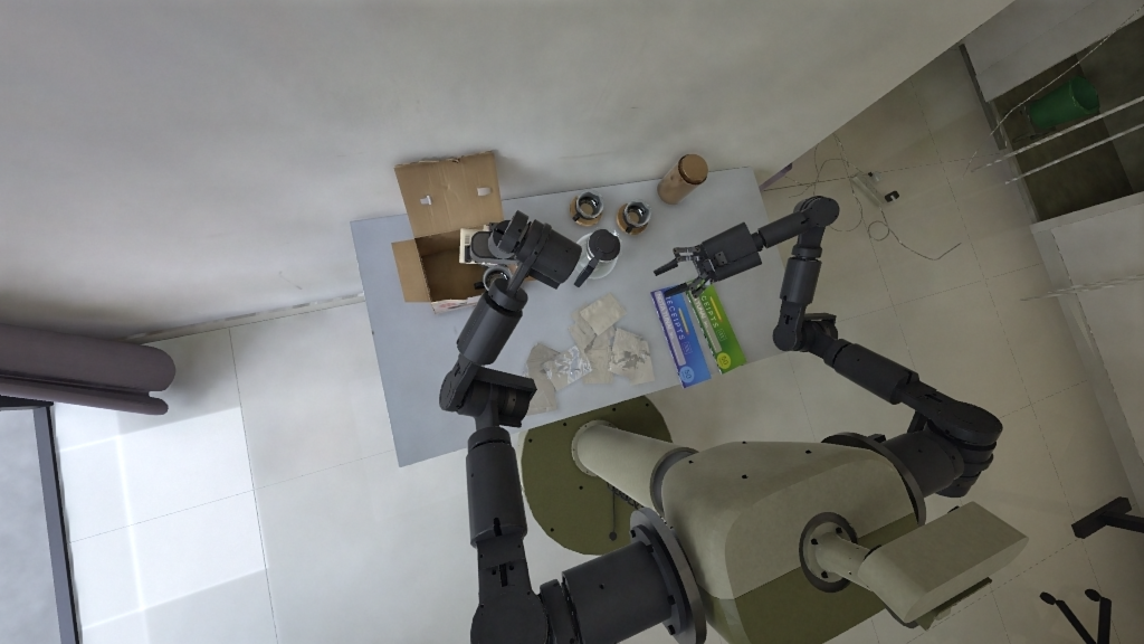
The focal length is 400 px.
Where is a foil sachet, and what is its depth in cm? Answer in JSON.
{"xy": [617, 365], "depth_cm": 108.0}
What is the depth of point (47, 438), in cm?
132.7
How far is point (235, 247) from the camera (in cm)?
96.5
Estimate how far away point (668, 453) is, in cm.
84.2
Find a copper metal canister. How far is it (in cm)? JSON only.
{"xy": [675, 182], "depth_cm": 111.2}
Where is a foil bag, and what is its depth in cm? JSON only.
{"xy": [611, 311], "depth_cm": 110.3}
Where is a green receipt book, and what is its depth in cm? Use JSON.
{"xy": [730, 352], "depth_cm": 116.8}
